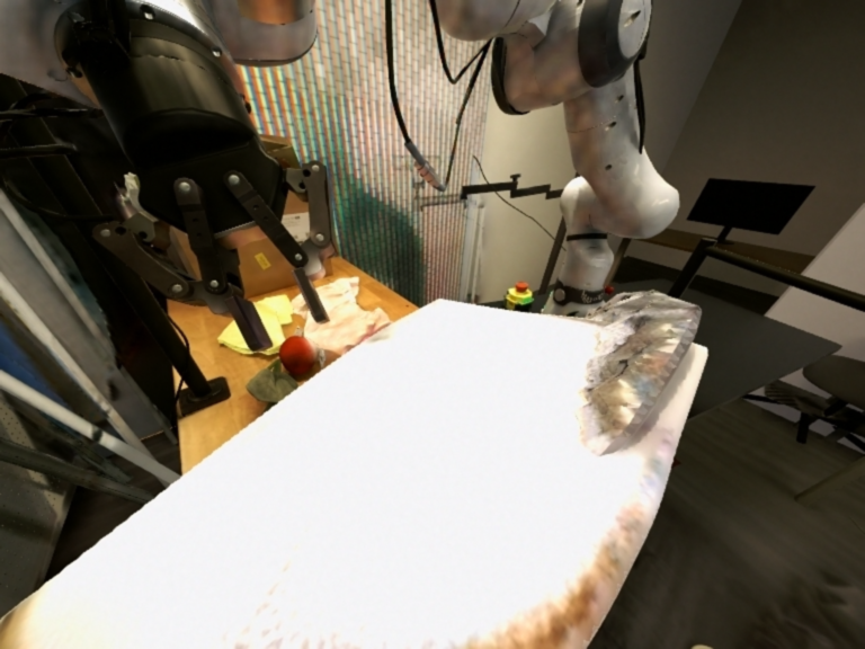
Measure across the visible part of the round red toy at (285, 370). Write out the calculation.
Actual size: about 14.6 cm
Endpoints: (257, 399), (313, 343)
Apparent size = sqrt((313 - 257)^2 + (399 - 343)^2) = 79 px
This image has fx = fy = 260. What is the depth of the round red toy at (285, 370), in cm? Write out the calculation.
Depth = focal length * actual size / apparent size = 260 * 14.6 / 79 = 48.1 cm
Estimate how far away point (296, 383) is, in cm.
52.1
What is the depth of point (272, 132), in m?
1.049
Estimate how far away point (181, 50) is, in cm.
14.5
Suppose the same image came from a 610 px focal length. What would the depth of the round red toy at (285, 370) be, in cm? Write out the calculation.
Depth = focal length * actual size / apparent size = 610 * 14.6 / 79 = 112.7 cm
